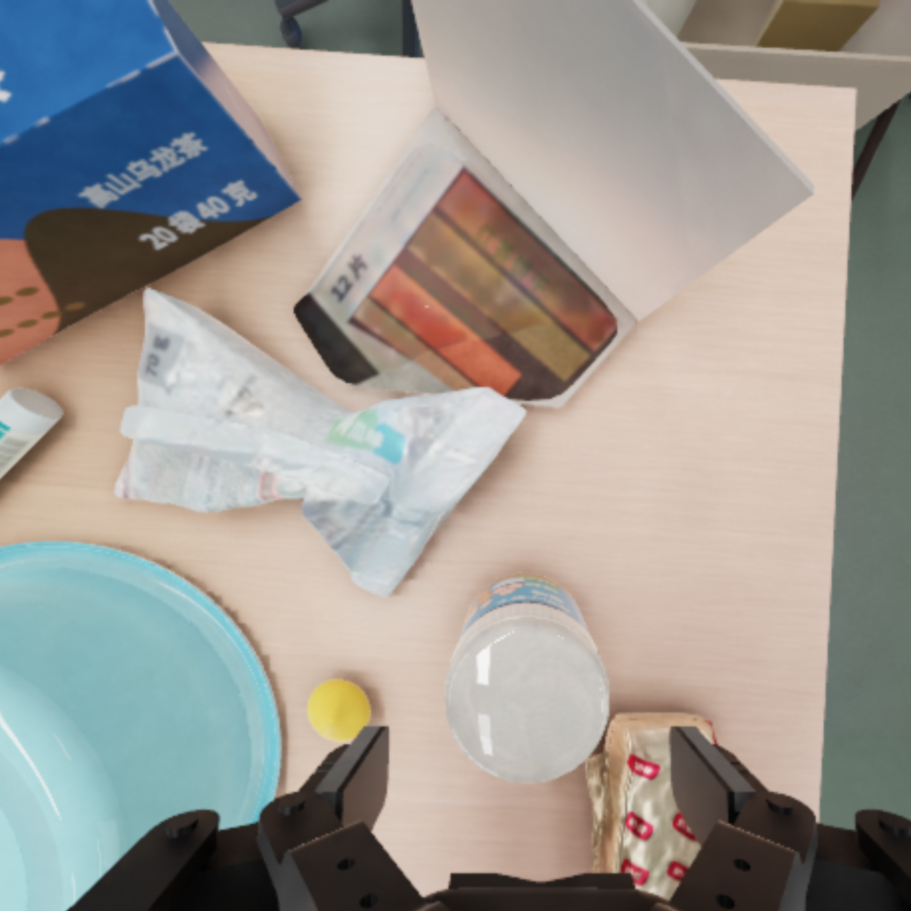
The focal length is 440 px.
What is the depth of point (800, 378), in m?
0.253
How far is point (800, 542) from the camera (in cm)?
25.9
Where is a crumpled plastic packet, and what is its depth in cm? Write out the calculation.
Pixel: (390, 481)
Opposite edges: (137, 404), (460, 499)
Apparent size = sqrt((460 - 137)^2 + (499 - 404)^2) = 337 px
Real size ≈ 16.5 cm
Depth = focal length * real size / apparent size = 440 * 16.5 / 337 = 21.5 cm
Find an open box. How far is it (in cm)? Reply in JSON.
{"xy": [578, 78], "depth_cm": 14.4}
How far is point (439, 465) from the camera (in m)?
0.222
